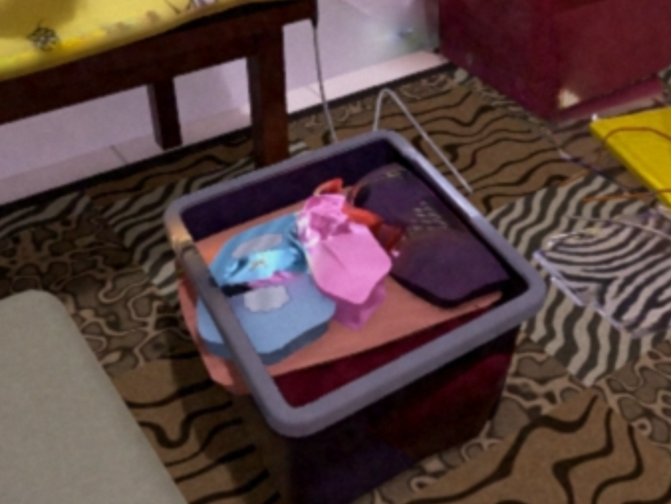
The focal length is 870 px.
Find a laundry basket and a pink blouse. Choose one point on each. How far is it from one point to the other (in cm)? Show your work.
Laundry basket: pixel (318, 463), depth ~ 92.9 cm
Pink blouse: pixel (336, 247), depth ~ 101.1 cm
Gap in the image plane ~ 23.1 cm
Depth gap = 101.1 - 92.9 = 8.2 cm
Distance = sqrt(gap in the image plane**2 + depth gap**2) = sqrt(23.1**2 + 8.2**2) = 24.5 cm
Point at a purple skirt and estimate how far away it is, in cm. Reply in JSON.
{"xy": [425, 239], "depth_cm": 107.7}
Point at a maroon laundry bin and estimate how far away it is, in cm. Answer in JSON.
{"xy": [580, 12], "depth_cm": 165.6}
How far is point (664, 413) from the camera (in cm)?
116.1
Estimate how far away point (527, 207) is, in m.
1.518
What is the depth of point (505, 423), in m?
1.138
